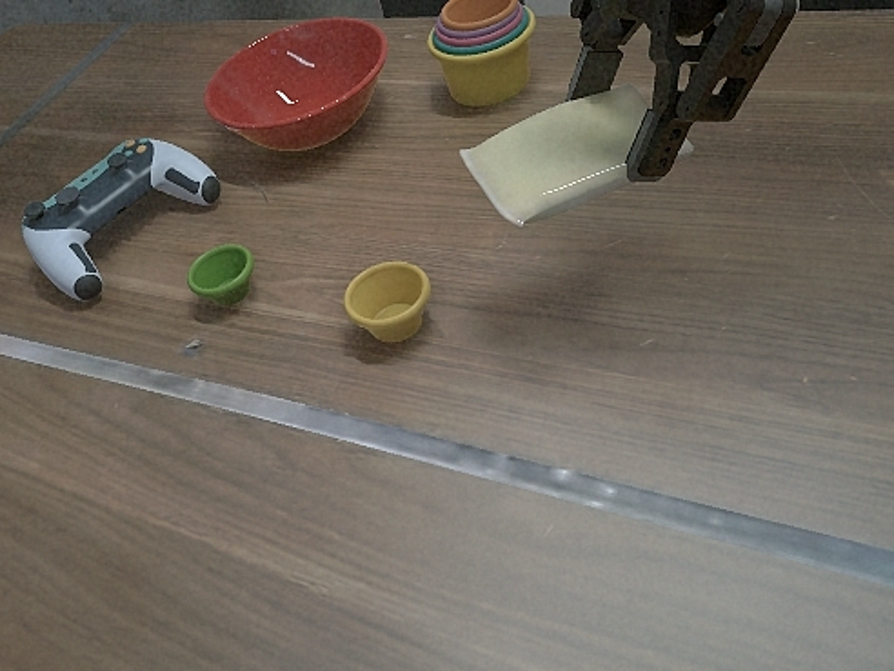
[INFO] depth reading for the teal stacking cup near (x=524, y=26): 64.3 cm
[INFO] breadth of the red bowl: 15.1 cm
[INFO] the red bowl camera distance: 75.9 cm
